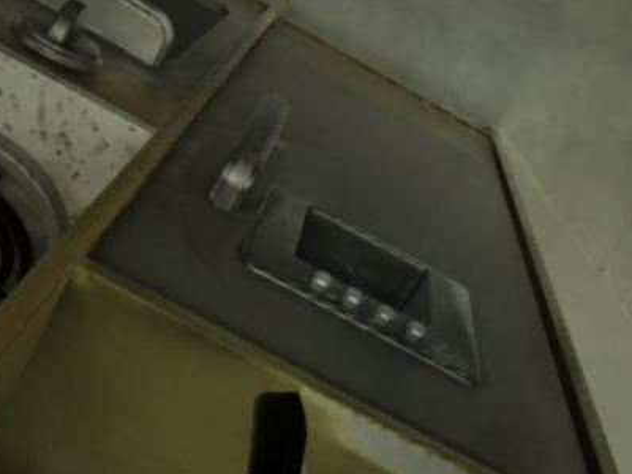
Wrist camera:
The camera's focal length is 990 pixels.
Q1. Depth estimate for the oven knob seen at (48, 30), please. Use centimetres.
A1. That's 57.3 cm.

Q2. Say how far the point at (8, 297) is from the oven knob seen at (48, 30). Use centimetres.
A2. approx 27.3 cm

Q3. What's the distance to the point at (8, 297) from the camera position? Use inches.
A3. About 13.5 in.

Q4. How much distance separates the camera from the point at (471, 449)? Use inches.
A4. 17.1 in.

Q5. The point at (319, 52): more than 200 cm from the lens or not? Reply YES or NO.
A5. NO

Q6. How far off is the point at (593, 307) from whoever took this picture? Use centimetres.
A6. Around 117.9 cm.

